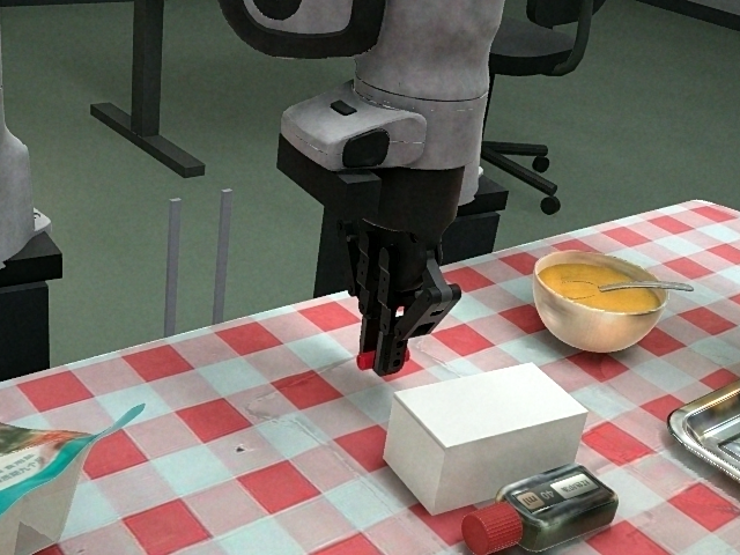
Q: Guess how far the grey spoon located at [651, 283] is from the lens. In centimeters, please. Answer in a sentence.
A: In this image, the depth of the grey spoon located at [651, 283] is roughly 85.7 cm.
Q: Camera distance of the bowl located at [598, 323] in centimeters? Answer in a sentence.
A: From the viewpoint of this photo, the bowl located at [598, 323] is 81.0 cm away.
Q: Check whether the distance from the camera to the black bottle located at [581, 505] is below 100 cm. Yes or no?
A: yes
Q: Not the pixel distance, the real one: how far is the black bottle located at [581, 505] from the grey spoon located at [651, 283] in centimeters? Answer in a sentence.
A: The estimated distance from the grey spoon located at [651, 283] to the black bottle located at [581, 505] is 28.9 cm.
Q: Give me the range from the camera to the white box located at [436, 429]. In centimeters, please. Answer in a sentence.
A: The range from the camera to the white box located at [436, 429] is 62.7 cm.
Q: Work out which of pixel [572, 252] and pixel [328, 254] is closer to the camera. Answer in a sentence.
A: Of pixel [572, 252] and pixel [328, 254], the camera is closer to pixel [572, 252].
